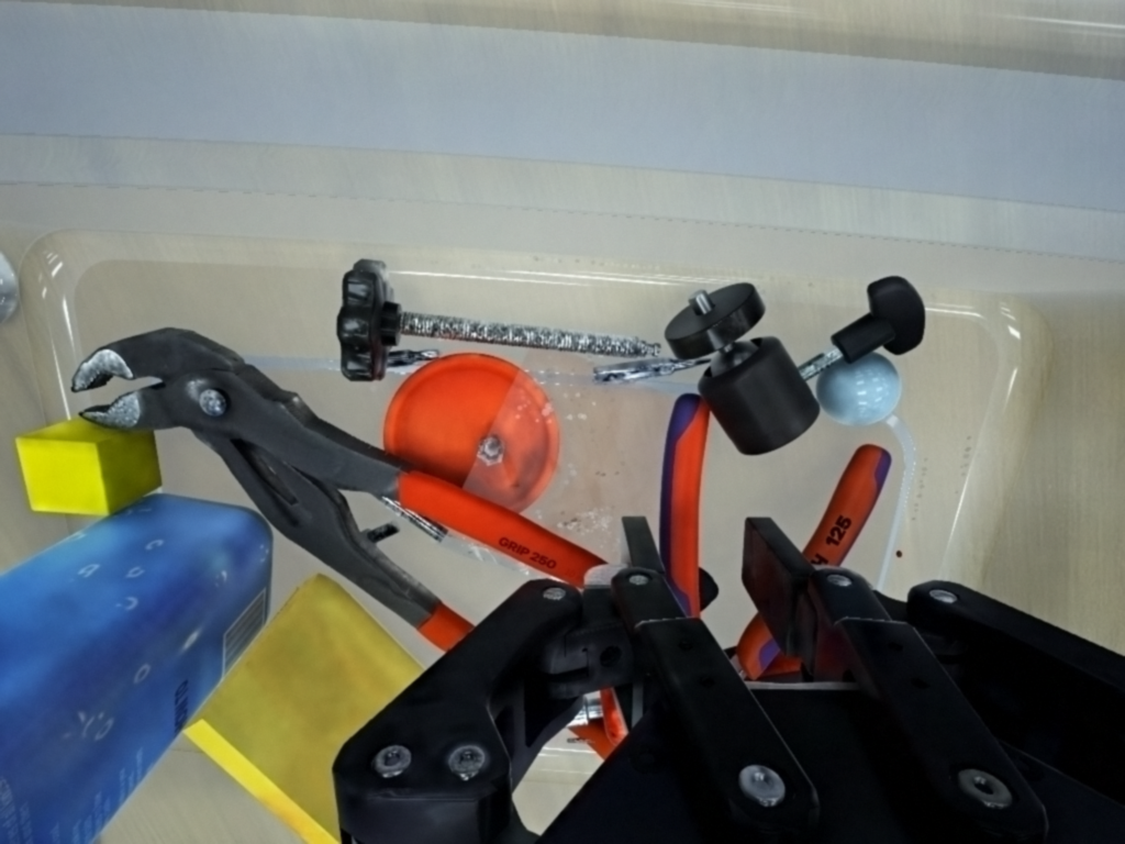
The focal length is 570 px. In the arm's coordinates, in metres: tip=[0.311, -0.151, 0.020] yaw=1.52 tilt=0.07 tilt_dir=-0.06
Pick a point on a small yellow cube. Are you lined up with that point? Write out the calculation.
Small yellow cube: pixel (74, 475)
Spot straight below the gripper: (684, 520)
Gap right in the picture ≈ -0.197 m
Gap up in the picture ≈ 0.017 m
Picture right, in the arm's axes = (cos(yaw), sin(yaw)) = (cos(1.52), sin(1.52)) = (0.051, 0.999)
Picture up, in the arm's axes = (-sin(yaw), cos(yaw)) = (-0.999, 0.051)
Move = gap right × picture right + gap up × picture up = -0.197 × (0.051, 0.999) + 0.017 × (-0.999, 0.051) = (-0.027, -0.196) m
Target = tip + move = (0.311, -0.151) + (-0.027, -0.196) = (0.284, -0.347) m
Distance to move = √((-0.027)² + (-0.196)²) = 0.198 m
Lined up (within 0.02 m)? 0.198 ≥ 0.02, so no
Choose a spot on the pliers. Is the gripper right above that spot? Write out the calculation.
Pliers: pixel (213, 378)
Spot straight below the gripper: (684, 520)
Gap right in the picture ≈ -0.151 m
Gap up in the picture ≈ 0.047 m
Picture right, in the arm's axes = (cos(yaw), sin(yaw)) = (cos(1.52), sin(1.52)) = (0.051, 0.999)
Picture up, in the arm's axes = (-sin(yaw), cos(yaw)) = (-0.999, 0.051)
Move = gap right × picture right + gap up × picture up = -0.151 × (0.051, 0.999) + 0.047 × (-0.999, 0.051) = (-0.055, -0.148) m
Target = tip + move = (0.311, -0.151) + (-0.055, -0.148) = (0.256, -0.299) m
Distance to move = √((-0.055)² + (-0.148)²) = 0.158 m
Lined up (within 0.02 m)? 0.158 ≥ 0.02, so no
